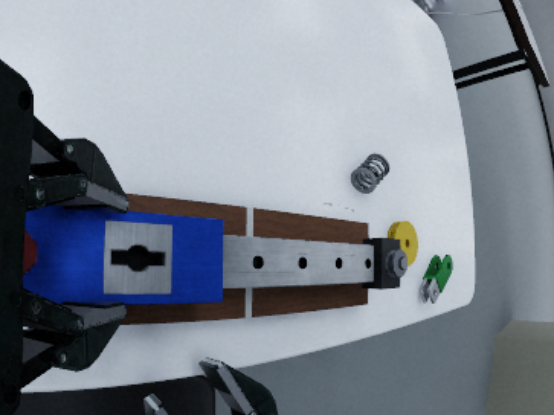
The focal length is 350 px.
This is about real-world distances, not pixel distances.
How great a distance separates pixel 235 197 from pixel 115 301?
0.150 meters

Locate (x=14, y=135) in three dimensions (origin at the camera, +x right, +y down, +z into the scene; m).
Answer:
(-0.058, -0.018, 0.062)

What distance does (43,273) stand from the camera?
0.124m

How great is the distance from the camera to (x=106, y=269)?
0.142 meters

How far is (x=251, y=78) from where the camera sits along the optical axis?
30.4 centimetres

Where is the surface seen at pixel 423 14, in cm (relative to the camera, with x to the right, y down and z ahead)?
(31.2, -40.9, 61.6)

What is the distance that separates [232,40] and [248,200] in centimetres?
15.1

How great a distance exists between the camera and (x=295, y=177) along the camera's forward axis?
0.321 meters

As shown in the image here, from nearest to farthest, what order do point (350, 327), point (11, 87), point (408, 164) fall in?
point (11, 87), point (350, 327), point (408, 164)

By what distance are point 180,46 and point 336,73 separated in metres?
0.192

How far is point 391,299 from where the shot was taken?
39.7 centimetres

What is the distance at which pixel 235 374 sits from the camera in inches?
7.40

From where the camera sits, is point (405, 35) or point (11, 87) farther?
point (405, 35)

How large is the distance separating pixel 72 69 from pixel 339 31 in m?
0.325

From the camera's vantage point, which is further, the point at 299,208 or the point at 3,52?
the point at 299,208

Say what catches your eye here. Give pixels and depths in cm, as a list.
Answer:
- spring (376, 180): 35.3 cm
- green bracket (434, 289): 42.7 cm

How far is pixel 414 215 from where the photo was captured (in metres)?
0.451

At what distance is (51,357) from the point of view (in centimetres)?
8.9
